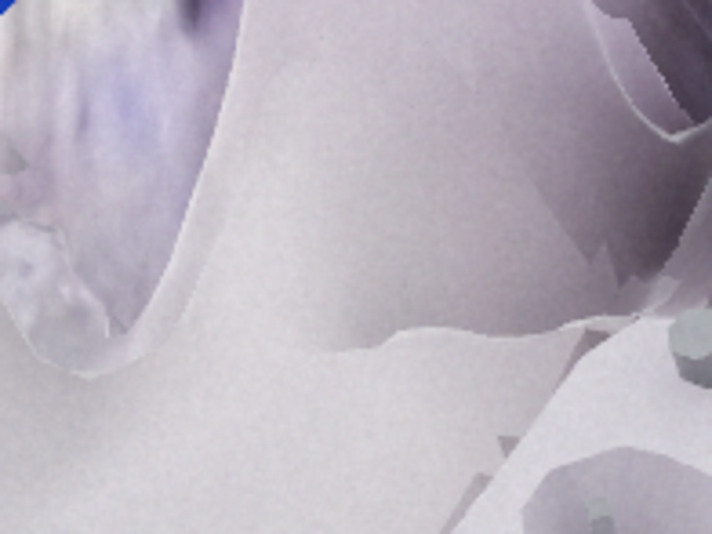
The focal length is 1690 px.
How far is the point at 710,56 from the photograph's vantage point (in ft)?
0.530

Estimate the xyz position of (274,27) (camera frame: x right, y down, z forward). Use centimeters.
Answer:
(-0.7, -2.0, 13.9)

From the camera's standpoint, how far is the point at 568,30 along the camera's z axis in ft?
0.452

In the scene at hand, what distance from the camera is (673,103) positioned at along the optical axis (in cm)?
15.1

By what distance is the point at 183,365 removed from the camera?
126mm

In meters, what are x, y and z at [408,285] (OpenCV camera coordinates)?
(0.004, 0.001, 0.132)

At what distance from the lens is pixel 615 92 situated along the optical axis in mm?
139

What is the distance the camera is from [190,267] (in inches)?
5.67

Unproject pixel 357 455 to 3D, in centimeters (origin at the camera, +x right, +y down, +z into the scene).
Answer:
(0.0, 1.2, 11.3)

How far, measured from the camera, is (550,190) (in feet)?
0.432

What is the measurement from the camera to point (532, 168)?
5.20 inches

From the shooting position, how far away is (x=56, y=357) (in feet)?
0.515
